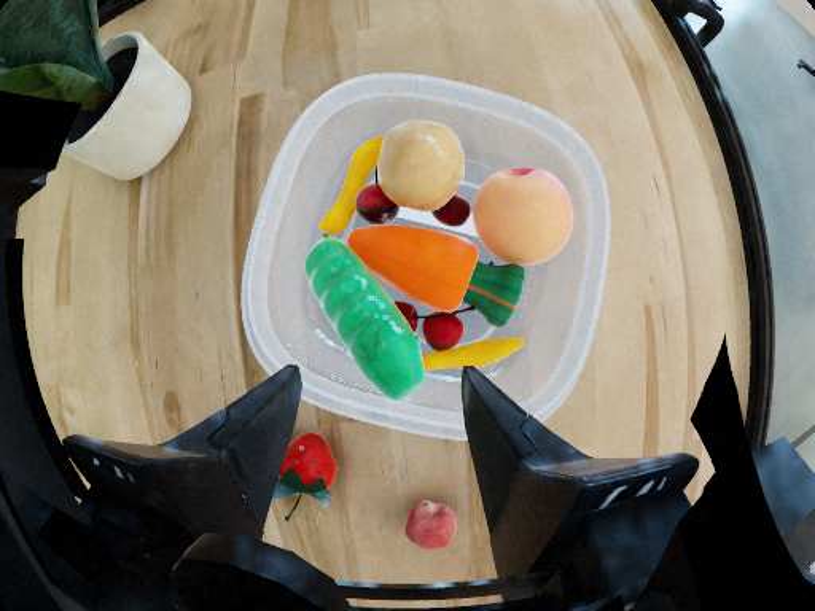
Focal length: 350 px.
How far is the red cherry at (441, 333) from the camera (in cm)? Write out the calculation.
True size ≈ 2.2 cm
Opposite edges: (423, 336), (464, 330)
Size in pixels = √((464 - 423)² + (336 - 330)²) = 41 px
Distance from the camera = focal length · true size / size in pixels = 350 · 2.2 / 41 = 18.8 cm
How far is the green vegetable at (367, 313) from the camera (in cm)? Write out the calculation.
True size ≈ 2.9 cm
Opposite edges: (338, 335), (391, 297)
Size in pixels = √((391 - 338)² + (335 - 297)²) = 65 px
Distance from the camera = focal length · true size / size in pixels = 350 · 2.9 / 65 = 15.6 cm
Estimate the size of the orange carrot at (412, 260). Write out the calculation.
True size ≈ 9.2 cm
Opposite edges: (347, 239), (520, 297)
Size in pixels = √((520 - 347)² + (297 - 239)²) = 182 px
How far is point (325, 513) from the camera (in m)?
0.198
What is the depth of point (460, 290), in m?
0.160
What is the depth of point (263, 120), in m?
0.201
